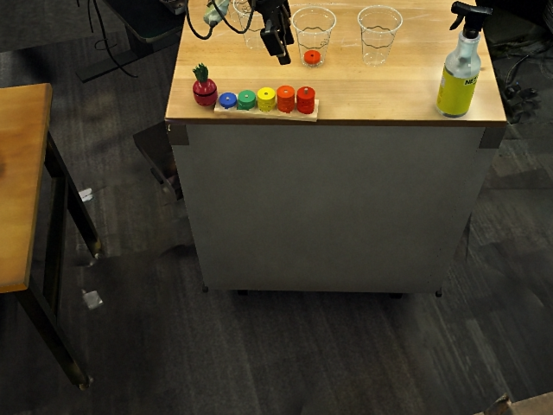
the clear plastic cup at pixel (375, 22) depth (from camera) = 131 centimeters.
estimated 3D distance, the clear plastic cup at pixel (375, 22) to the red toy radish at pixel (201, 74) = 41 centimeters.
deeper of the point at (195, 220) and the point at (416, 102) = The point at (195, 220).
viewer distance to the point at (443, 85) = 119 centimeters.
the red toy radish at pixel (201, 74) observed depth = 120 centimeters.
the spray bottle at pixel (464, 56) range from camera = 112 centimeters.
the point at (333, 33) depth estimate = 141 centimeters.
